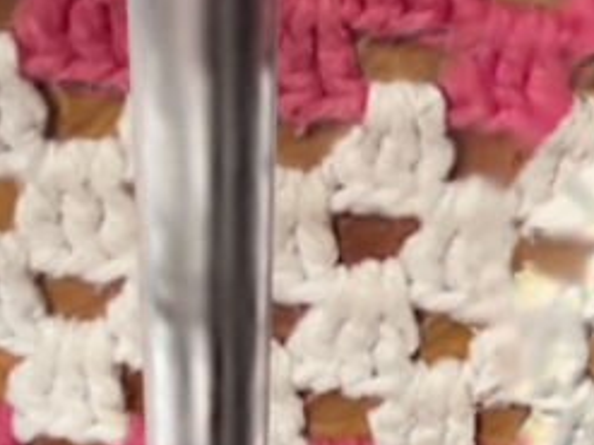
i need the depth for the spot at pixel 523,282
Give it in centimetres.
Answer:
14.1 cm
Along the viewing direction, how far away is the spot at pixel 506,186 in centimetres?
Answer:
13.4 cm
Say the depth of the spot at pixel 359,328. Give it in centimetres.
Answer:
13.8 cm
